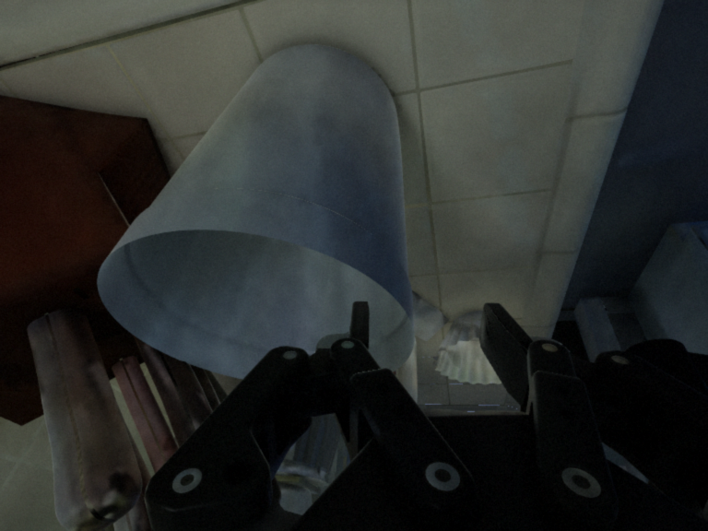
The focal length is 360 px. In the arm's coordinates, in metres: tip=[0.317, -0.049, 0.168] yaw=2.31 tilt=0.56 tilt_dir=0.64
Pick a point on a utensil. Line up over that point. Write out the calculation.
Utensil: pixel (152, 415)
Where the gripper would land: (413, 114)
Offset right in the picture ≈ -0.162 m
Offset up in the picture ≈ -0.095 m
Picture right, in the arm's axes = (cos(yaw), sin(yaw)) = (cos(2.31), sin(2.31)) = (-0.674, 0.739)
Picture up, in the arm's axes = (-sin(yaw), cos(yaw)) = (-0.739, -0.674)
Move = offset right × picture right + offset up × picture up = -0.162 × (-0.674, 0.739) + (-0.095) × (-0.739, -0.674) = (0.179, -0.056) m
Goal = tip + move = (0.317, -0.049) + (0.179, -0.056) = (0.496, -0.105) m
Distance to move = √(0.179² + (-0.056)²) = 0.188 m
Lined up before the move (within 0.02 m)? 0.188 ≥ 0.02, so no
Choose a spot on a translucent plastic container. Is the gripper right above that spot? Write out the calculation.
Translucent plastic container: pixel (195, 281)
Where the gripper would land: (413, 114)
Offset right in the picture ≈ -0.136 m
Offset up in the picture ≈ -0.035 m
Picture right, in the arm's axes = (cos(yaw), sin(yaw)) = (cos(2.31), sin(2.31)) = (-0.674, 0.739)
Picture up, in the arm's axes = (-sin(yaw), cos(yaw)) = (-0.739, -0.674)
Move = offset right × picture right + offset up × picture up = -0.136 × (-0.674, 0.739) + (-0.035) × (-0.739, -0.674) = (0.118, -0.077) m
Goal = tip + move = (0.317, -0.049) + (0.118, -0.077) = (0.435, -0.126) m
Distance to move = √(0.118² + (-0.077)²) = 0.141 m
Lined up (within 0.02 m)? 0.141 ≥ 0.02, so no
